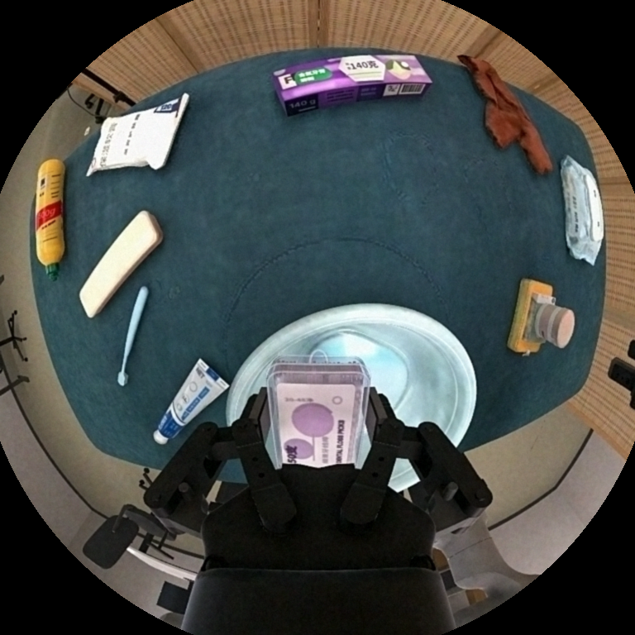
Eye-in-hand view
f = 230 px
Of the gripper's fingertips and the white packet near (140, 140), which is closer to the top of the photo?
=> the white packet near (140, 140)
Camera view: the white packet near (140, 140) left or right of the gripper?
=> left
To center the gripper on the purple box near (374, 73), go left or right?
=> right
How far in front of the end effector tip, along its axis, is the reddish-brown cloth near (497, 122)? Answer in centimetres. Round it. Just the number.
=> 12
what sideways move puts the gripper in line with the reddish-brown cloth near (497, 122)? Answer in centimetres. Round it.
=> right by 26
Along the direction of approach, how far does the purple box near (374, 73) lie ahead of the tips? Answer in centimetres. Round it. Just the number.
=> 10
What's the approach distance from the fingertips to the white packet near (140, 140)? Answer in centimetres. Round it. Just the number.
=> 11
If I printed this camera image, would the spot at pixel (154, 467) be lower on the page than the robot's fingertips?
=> yes
